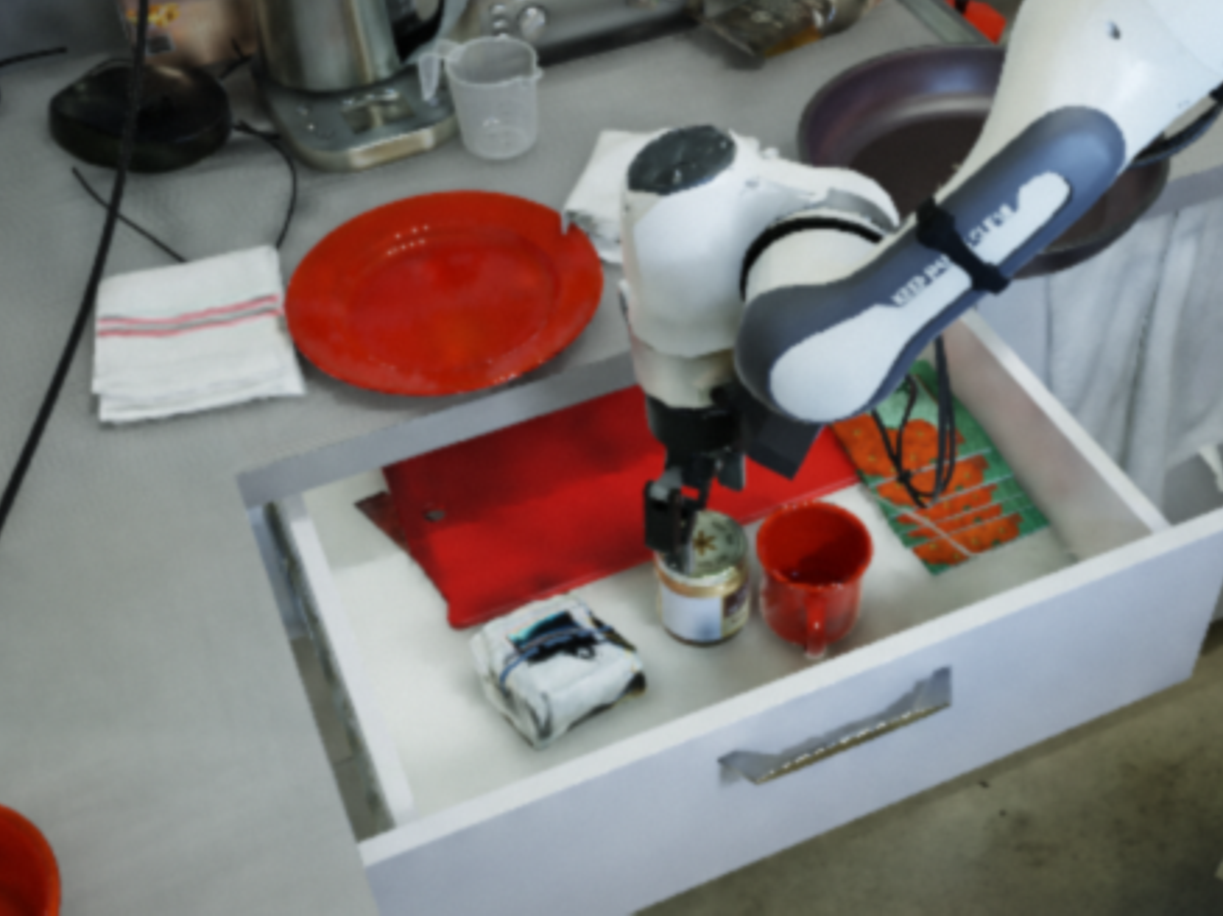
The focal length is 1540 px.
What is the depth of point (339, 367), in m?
1.185
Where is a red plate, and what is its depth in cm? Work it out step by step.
Location: (395, 263)
Edge pixels: (288, 293), (602, 293)
Span in pixels = 602 - 288 = 314 px
Real span ~ 25.6 cm
Depth = focal length * real span / span in pixels = 1540 * 25.6 / 314 = 125.6 cm
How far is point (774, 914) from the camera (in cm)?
187.2
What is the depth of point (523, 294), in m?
1.273
